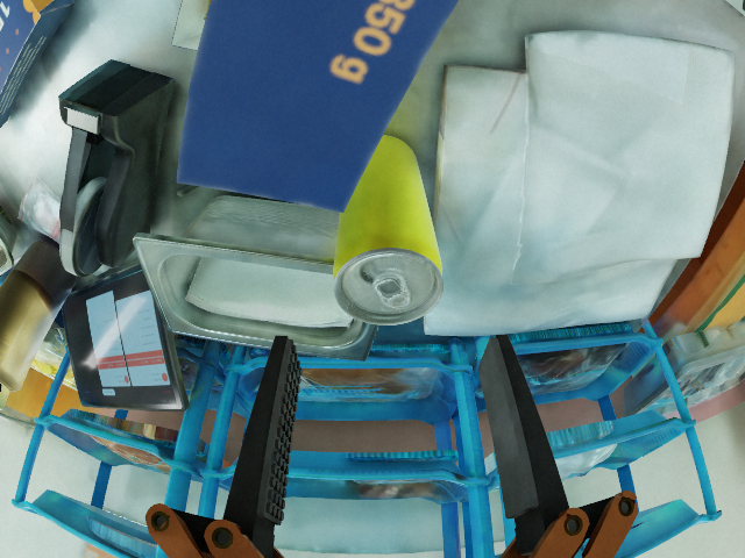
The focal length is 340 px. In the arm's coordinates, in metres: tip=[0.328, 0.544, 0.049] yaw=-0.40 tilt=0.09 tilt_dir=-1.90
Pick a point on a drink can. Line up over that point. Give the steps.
Drink can: at (389, 234)
Going straight down, the gripper lands at: (388, 280)
Gap right in the image ≈ -0.001 m
Gap up in the image ≈ 0.020 m
Image right, in the arm's axes = (cos(yaw), sin(yaw)) = (cos(-0.40), sin(-0.40)) = (0.921, -0.389)
Image up, in the arm's axes = (-sin(yaw), cos(yaw)) = (0.389, 0.921)
Move = gap right × image right + gap up × image up = -0.001 × (0.921, -0.389) + 0.020 × (0.389, 0.921) = (0.007, 0.019) m
New position = tip + move = (0.328, 0.544) + (0.007, 0.019) = (0.335, 0.563) m
Distance to move = √(0.007² + 0.019²) = 0.02025 m
Lined up already (within 0.02 m)? 0.02025 ≥ 0.02, so no
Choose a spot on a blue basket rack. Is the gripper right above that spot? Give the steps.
Blue basket rack: at (309, 471)
Going straight down, the gripper lands at: (388, 280)
Gap right in the image ≈ -0.070 m
Gap up in the image ≈ -0.233 m
Image right, in the arm's axes = (cos(yaw), sin(yaw)) = (cos(-0.40), sin(-0.40)) = (0.921, -0.389)
Image up, in the arm's axes = (-sin(yaw), cos(yaw)) = (0.389, 0.921)
Move = gap right × image right + gap up × image up = -0.070 × (0.921, -0.389) + (-0.233) × (0.389, 0.921) = (-0.155, -0.187) m
New position = tip + move = (0.328, 0.544) + (-0.155, -0.187) = (0.173, 0.357) m
Distance to move = √((-0.155)² + (-0.187)²) = 0.243 m
Lined up (within 0.02 m)? 0.243 ≥ 0.02, so no
